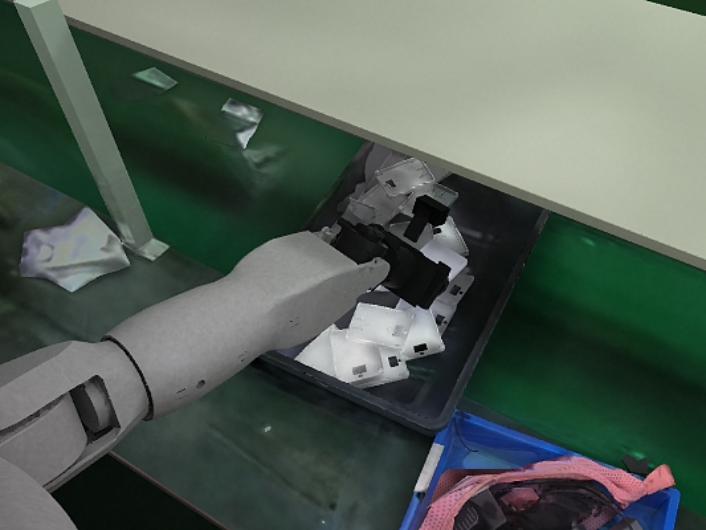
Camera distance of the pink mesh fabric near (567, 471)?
The pink mesh fabric near (567, 471) sits about 93.8 cm away.
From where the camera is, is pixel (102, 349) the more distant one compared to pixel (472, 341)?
no
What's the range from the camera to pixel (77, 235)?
The depth is 136.7 cm.
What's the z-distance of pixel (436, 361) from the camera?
Looks like 117.2 cm.
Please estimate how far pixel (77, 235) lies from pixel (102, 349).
They're about 68.7 cm apart.
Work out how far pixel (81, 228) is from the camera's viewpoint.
Estimated at 137.4 cm.
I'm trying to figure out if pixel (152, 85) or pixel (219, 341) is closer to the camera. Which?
That would be pixel (219, 341).
